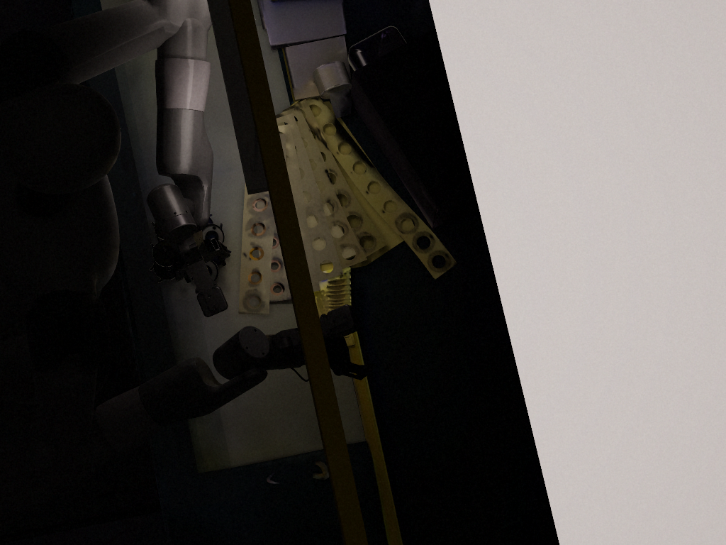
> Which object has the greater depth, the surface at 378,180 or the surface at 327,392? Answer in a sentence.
The surface at 378,180 sits farther back.
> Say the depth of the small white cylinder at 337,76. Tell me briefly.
4.54 m.
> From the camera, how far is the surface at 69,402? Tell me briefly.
Maybe 3.99 m.
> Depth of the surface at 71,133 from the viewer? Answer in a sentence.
It's roughly 3.70 m from the lens.
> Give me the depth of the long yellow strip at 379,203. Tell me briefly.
4.54 m, roughly.
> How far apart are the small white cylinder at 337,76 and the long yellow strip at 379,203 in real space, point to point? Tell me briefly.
0.24 m or so.
